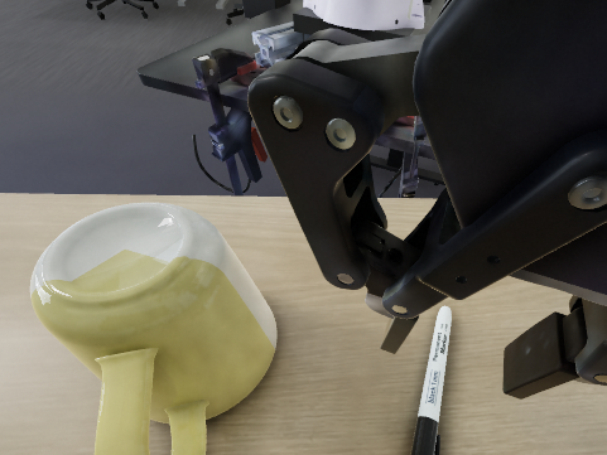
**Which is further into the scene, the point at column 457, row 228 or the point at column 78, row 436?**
point at column 78, row 436

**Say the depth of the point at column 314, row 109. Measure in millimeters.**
52

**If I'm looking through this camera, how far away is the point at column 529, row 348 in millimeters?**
89

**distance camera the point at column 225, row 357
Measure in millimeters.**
148

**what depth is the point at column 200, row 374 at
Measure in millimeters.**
142

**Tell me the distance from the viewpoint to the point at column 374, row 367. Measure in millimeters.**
181

